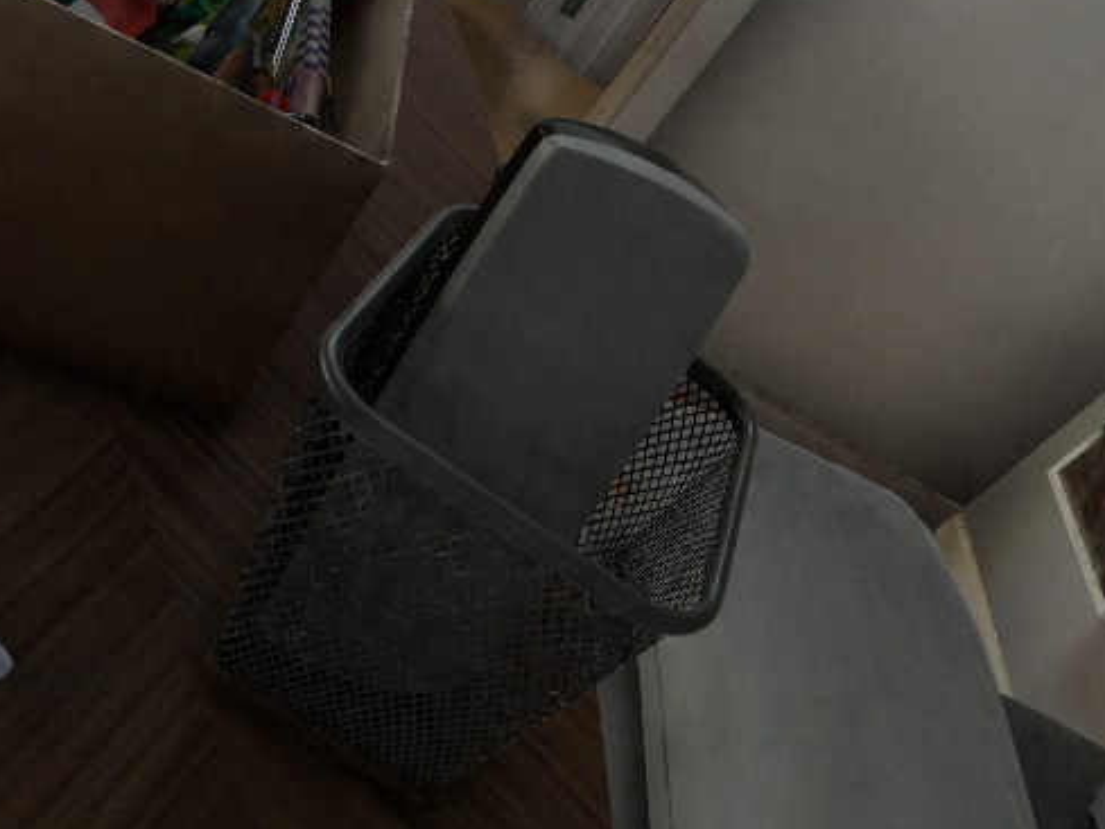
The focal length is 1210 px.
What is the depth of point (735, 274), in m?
0.287
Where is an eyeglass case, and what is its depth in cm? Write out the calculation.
Pixel: (568, 249)
Edges: (456, 242), (675, 388)
Span in pixels = √((675 - 456)² + (388 - 242)²) = 263 px
True span ≈ 6.3 cm
Depth = focal length · true span / span in pixels = 1210 · 6.3 / 263 = 29.0 cm
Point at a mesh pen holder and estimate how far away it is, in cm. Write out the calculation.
Pixel: (335, 360)
Edges: (304, 415), (646, 648)
Span in pixels = √((646 - 304)² + (648 - 415)²) = 414 px
True span ≈ 8.5 cm
Depth = focal length · true span / span in pixels = 1210 · 8.5 / 414 = 24.8 cm
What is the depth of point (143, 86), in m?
0.277
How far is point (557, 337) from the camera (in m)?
0.278
